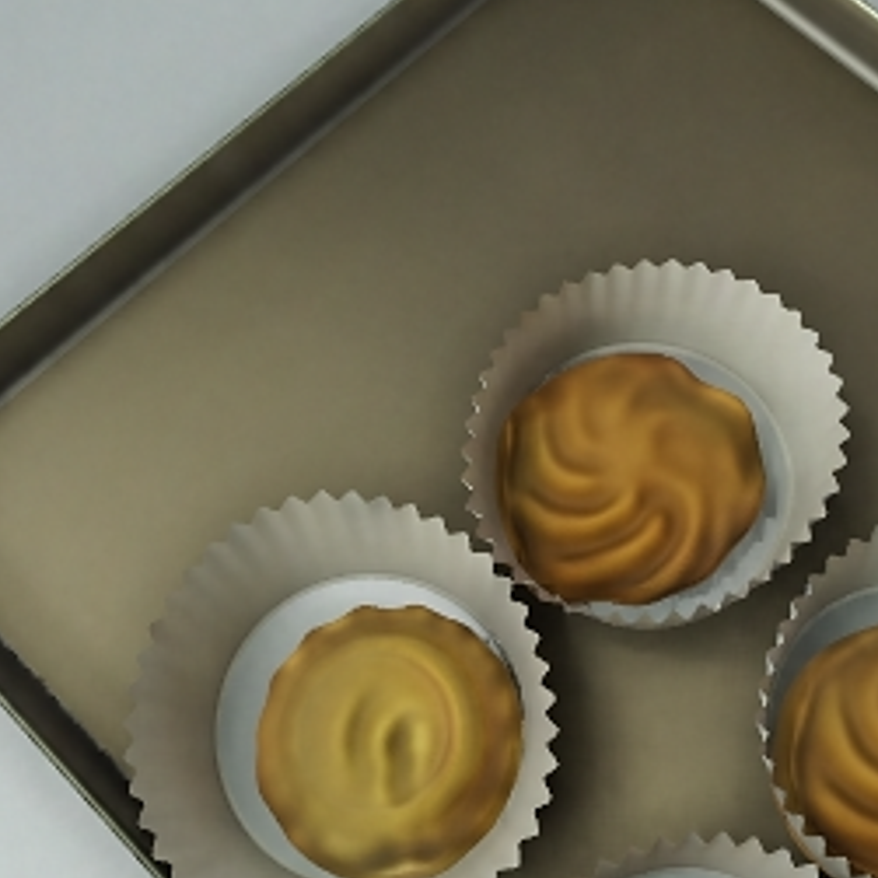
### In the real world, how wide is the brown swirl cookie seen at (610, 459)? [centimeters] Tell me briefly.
Looks like 4.3 centimetres.

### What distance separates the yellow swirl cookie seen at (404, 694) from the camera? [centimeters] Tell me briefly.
19.0 centimetres, roughly.

